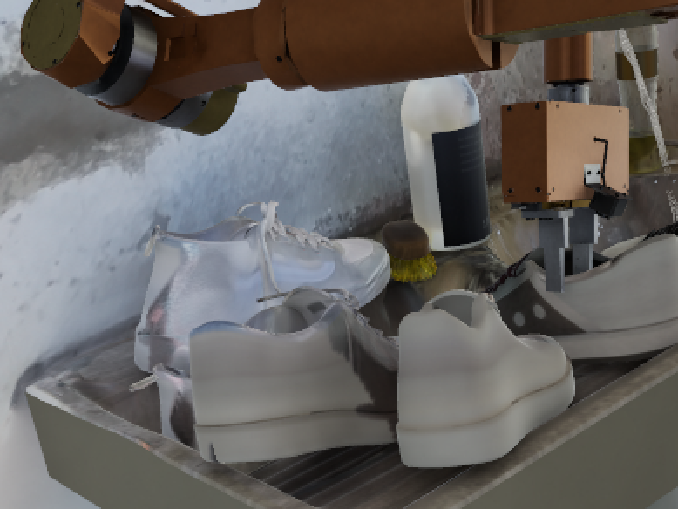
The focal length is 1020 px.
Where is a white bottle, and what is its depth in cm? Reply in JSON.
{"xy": [431, 147], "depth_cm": 119.4}
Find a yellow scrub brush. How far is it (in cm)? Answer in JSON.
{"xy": [412, 244], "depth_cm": 115.7}
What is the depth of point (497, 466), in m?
0.743
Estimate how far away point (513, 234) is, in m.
1.348
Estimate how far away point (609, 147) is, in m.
0.926
